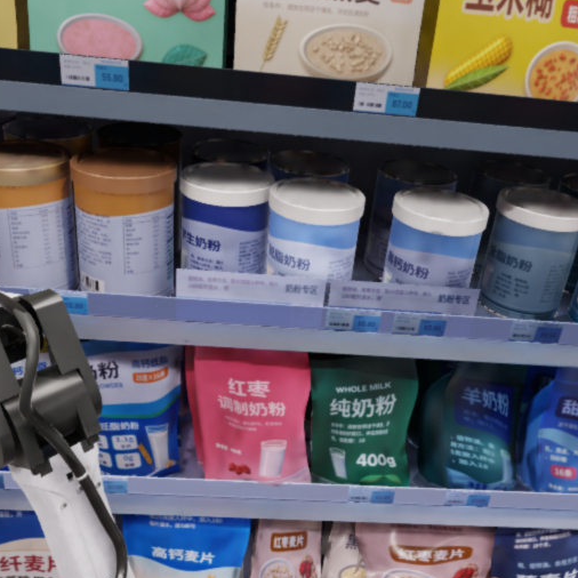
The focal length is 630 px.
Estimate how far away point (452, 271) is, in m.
0.842
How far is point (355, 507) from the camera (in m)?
1.013
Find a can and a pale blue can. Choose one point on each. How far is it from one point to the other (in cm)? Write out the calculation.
Can: pixel (21, 249), depth ≈ 80.0 cm
Pale blue can: pixel (446, 219), depth ≈ 80.4 cm
Difference in the image plane ≈ 54.6 cm
Depth difference = 80.4 − 80.0 = 0.4 cm
Straight-line distance = √(difference in the image plane² + depth difference²) = √(54.6² + 0.4²) = 54.6 cm
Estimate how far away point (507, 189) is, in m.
0.947
